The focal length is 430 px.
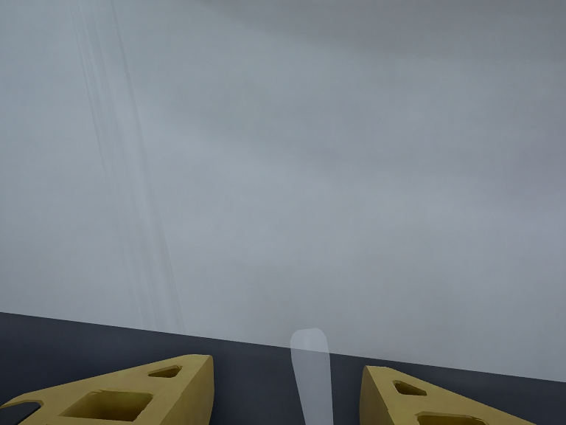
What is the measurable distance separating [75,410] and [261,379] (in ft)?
0.15

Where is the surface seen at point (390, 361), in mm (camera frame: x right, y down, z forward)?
(25, 35, 103)

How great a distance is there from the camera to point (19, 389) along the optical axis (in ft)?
0.35

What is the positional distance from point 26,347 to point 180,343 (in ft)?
0.13

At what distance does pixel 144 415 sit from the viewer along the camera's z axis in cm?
6.6

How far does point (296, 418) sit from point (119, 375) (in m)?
0.04

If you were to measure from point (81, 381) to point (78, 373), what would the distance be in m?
0.04

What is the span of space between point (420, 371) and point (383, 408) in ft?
0.10

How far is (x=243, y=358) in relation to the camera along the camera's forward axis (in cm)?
10.5

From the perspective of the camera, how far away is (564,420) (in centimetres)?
9.8

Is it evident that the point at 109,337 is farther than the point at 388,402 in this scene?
Yes

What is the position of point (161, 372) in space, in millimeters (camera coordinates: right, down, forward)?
(-23, 31, 84)

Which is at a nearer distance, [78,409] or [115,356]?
[78,409]

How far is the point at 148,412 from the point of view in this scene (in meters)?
0.07

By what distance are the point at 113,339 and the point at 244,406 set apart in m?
0.04

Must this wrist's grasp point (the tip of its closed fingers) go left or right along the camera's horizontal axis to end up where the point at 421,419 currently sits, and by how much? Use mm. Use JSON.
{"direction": "right", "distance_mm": 22}

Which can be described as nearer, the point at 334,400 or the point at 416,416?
the point at 416,416

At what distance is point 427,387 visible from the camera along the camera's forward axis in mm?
80

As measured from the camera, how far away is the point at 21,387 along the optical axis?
0.351 feet

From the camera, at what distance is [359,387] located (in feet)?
0.34

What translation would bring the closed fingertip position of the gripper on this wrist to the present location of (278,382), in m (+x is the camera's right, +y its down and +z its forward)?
(-0.001, 0.004, 0.008)

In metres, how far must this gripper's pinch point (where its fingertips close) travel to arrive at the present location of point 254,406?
0.01

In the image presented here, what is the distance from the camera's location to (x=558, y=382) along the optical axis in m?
0.10

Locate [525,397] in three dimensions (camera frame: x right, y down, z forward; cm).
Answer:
(5.6, 4.2, 10.0)
